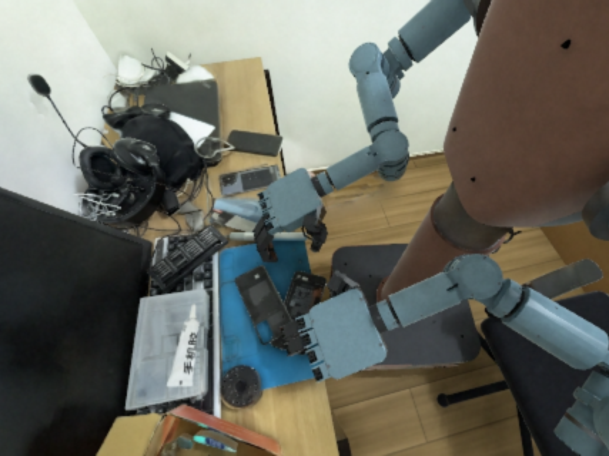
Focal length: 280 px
depth from camera for the spot at pixel (133, 338)
Measure in cm. A rough figure will do. Reply in plain English.
55 centimetres or so.
Going by depth from the camera, is the spot at pixel (253, 344) the nearer one relative to the dark grey laptop at (206, 110)? Write 1 for yes and 0 for no.
1
is the translucent plastic box at (154, 314) nearer to camera compared to the black headset at (140, 151)
Write 1 for yes and 0 for no.
1
What's the range from the camera to the black cloth bag at (171, 133)? Measure in cm. A rough figure will do. Reply in plain English.
79 centimetres from the camera.
What's the z-distance of the spot at pixel (196, 106) from the camera? Measure in cm. A rough figure will do. Reply in plain English.
It's roughly 88 centimetres from the lens.
The spot at pixel (188, 258) or the spot at pixel (23, 439), which one's closer? Reply in plain English.
The spot at pixel (23, 439), it seems.
If I'm looking through this camera, how far away is the spot at pixel (395, 284)? Measure in cm. A rough figure will do. Reply in plain English.
86 centimetres, roughly.
Please compute the straight-line distance between the black headset at (140, 151) and the spot at pixel (253, 344). Measure in cm. A rough figure will do. Reply in plain English.
Looks like 52 centimetres.
